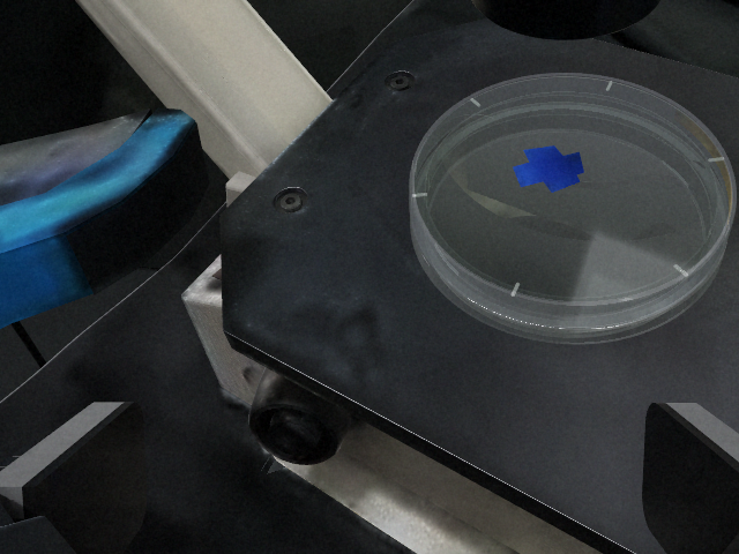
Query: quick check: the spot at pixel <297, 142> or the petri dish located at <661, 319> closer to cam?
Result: The petri dish located at <661, 319>.
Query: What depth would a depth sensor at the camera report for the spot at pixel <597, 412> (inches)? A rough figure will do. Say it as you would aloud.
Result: Seven inches.
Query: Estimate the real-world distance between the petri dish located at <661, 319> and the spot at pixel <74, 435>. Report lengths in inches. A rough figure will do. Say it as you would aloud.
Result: Six inches.
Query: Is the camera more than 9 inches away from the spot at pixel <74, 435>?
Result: No.
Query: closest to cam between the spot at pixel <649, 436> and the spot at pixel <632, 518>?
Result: The spot at pixel <649, 436>.
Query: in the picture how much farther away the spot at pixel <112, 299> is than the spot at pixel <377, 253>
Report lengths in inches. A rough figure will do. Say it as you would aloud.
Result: Forty-seven inches.
